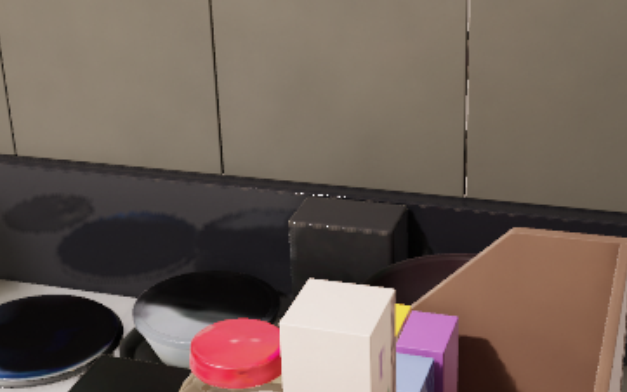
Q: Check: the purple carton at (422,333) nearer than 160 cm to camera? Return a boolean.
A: True
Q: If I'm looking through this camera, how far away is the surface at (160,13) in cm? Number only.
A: 136.6
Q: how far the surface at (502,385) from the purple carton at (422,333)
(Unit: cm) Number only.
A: 12.0
